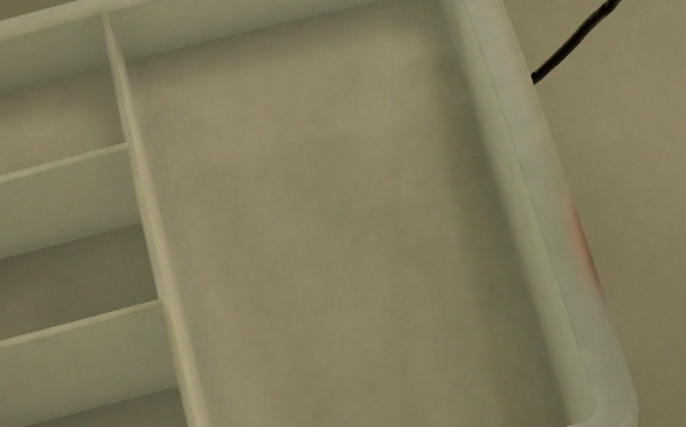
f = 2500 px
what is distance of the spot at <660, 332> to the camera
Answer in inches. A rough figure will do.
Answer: roughly 34 inches
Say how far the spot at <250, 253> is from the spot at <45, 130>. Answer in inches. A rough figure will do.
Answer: roughly 3 inches
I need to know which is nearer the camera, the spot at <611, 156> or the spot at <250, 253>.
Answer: the spot at <250, 253>
